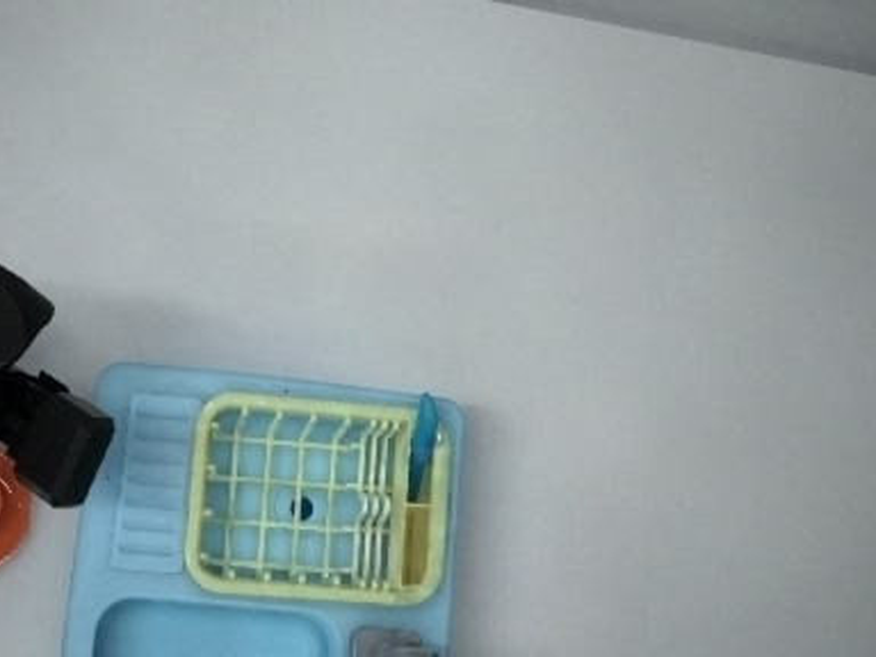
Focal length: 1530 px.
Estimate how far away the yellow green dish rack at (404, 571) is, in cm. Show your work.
True size ≈ 18.4 cm
Opposite edges: (189, 490), (446, 507)
Size in pixels = √((446 − 189)² + (507 − 490)²) = 258 px
Depth = focal length × true size ÷ size in pixels = 1530 × 18.4 ÷ 258 = 109.1 cm
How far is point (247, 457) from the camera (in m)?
1.15
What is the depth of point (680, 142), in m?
1.31
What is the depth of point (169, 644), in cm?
110.9
